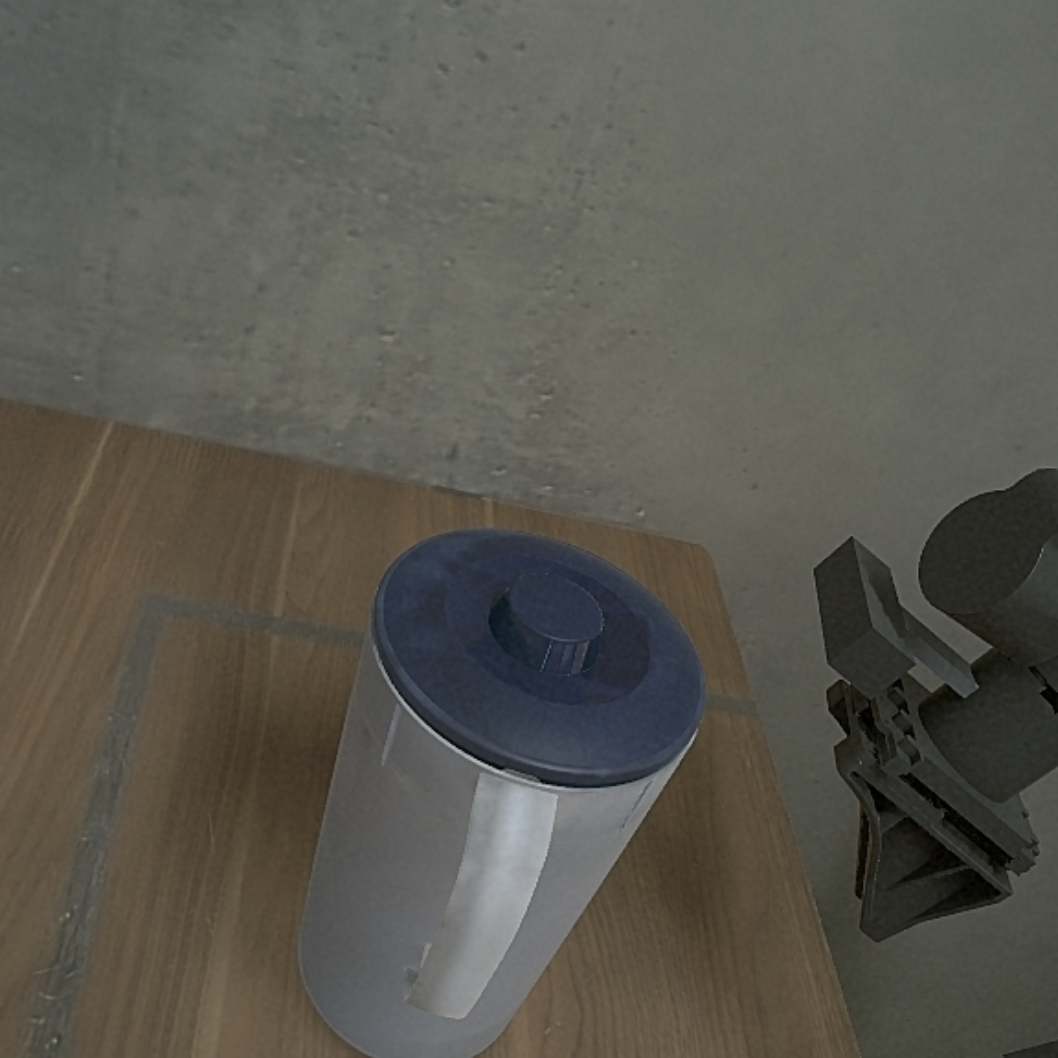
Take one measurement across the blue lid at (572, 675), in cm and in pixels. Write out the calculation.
Actual span ≈ 15.3 cm
Endpoints: (382, 580), (692, 735)
Span in the image = √((692 - 382)² + (735 - 580)²) = 347 px
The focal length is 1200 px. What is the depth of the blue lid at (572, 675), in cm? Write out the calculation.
Distance from the camera = focal length · actual span / span in the image = 1200 · 15.3 / 347 = 52.9 cm
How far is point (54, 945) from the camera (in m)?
0.662
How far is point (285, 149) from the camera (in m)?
0.912
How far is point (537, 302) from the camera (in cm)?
98.7
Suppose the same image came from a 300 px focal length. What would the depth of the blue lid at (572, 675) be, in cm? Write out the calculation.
Distance from the camera = focal length · actual span / span in the image = 300 · 15.3 / 347 = 13.2 cm
